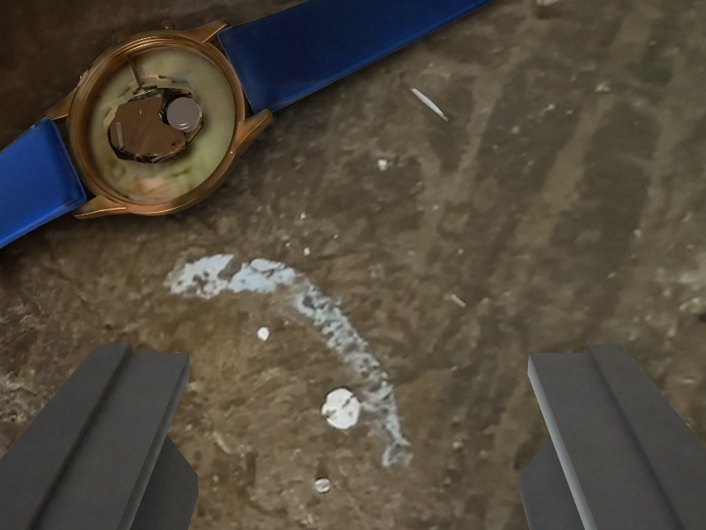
What distance separates the surface at <567, 78> from the camera? Reply in plain English.
=> 18.4 cm from the camera.
Guess how far the watch seen at <134, 164> is from the lens. Reply in plain English.
=> Somewhere near 19.6 cm.
What is the true 3D distance from the surface at <567, 78> to the watch seen at <134, 164>? Reply in plain English.
=> Estimated: 9.0 cm.
depth of the surface at <84, 73>
Reply in plain English.
=> About 19.7 cm.
distance camera the surface at <290, 495>
Reply in plain English.
=> I'd estimate 18.1 cm.
How far away from the viewer does the surface at <236, 342> sit? Reply in plain English.
=> Depth: 18.9 cm.
